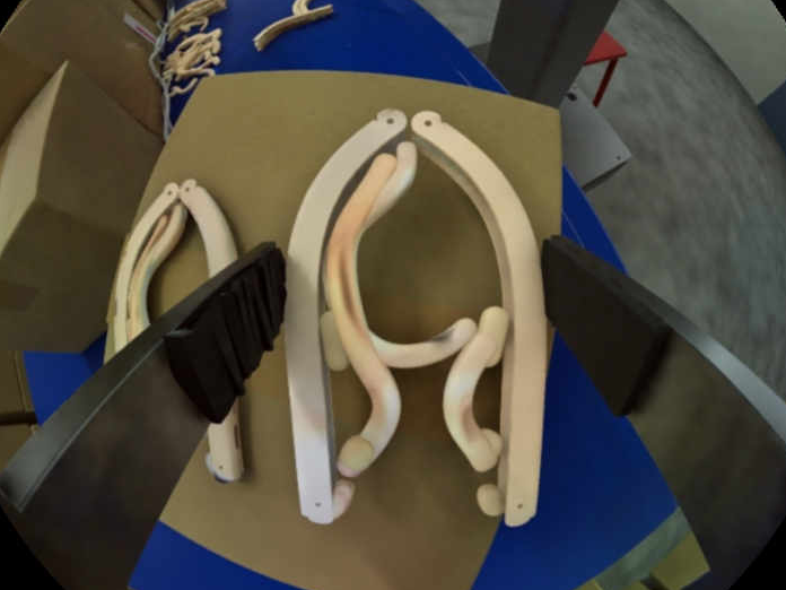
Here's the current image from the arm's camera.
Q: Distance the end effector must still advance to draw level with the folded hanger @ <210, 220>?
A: 3.2 cm
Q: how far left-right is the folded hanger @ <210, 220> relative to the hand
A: left 8.1 cm
